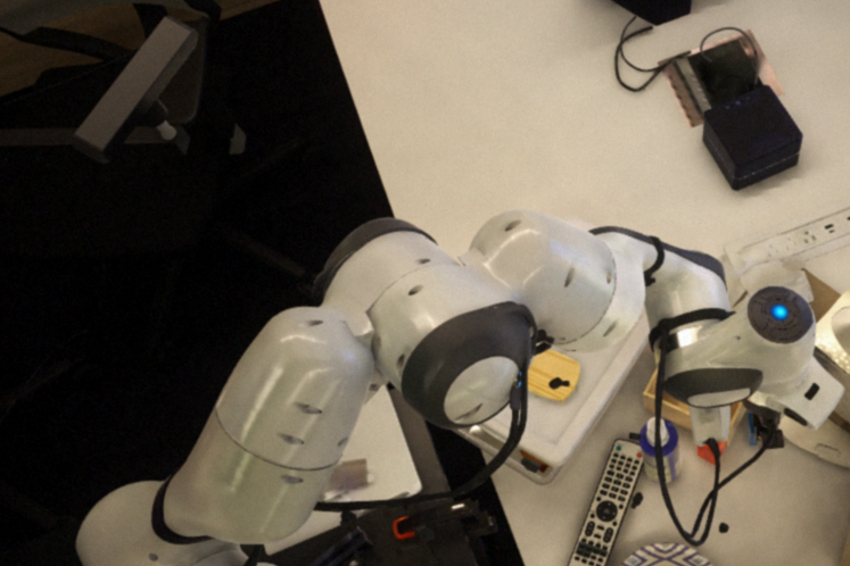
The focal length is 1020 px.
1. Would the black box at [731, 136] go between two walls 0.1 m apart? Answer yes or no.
No
